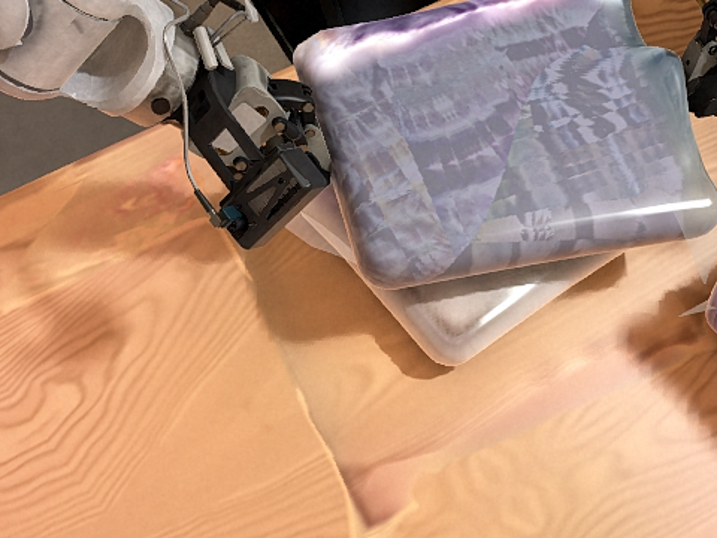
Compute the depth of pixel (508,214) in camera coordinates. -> 792 millimetres
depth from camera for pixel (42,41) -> 642 millimetres
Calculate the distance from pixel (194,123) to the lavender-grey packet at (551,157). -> 272 millimetres
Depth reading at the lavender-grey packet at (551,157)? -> 808 millimetres
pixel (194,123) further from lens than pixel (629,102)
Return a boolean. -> false
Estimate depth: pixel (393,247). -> 779 millimetres
